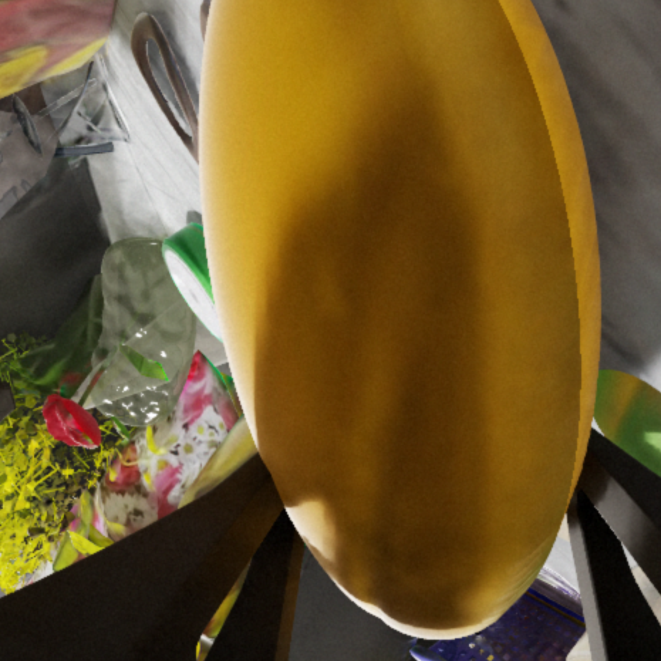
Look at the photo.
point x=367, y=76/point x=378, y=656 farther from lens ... point x=378, y=656
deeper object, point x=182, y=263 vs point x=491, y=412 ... point x=182, y=263
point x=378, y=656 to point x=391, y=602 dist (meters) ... 0.280
